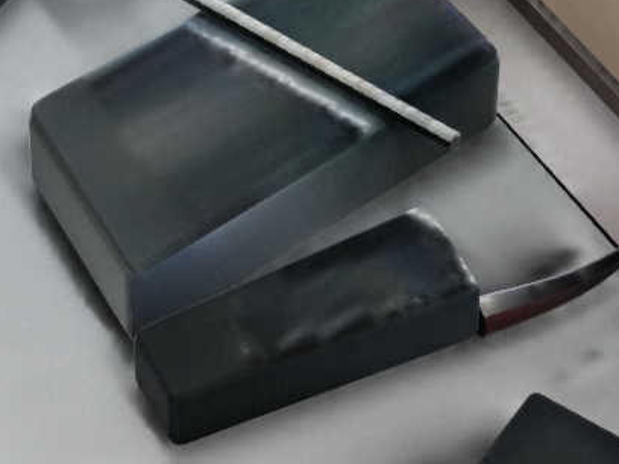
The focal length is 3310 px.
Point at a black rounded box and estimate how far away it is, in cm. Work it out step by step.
Position in the image: (217, 360)
Edge pixels: (147, 399), (464, 263)
Span in pixels = √((464 − 147)² + (399 − 263)²) = 345 px
Actual span ≈ 15.0 cm
Distance from the camera = focal length × actual span / span in pixels = 3310 × 15.0 / 345 = 143.9 cm
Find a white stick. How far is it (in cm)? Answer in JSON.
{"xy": [369, 94], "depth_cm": 146.3}
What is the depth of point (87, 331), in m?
1.423
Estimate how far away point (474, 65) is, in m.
1.492
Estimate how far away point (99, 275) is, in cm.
142.7
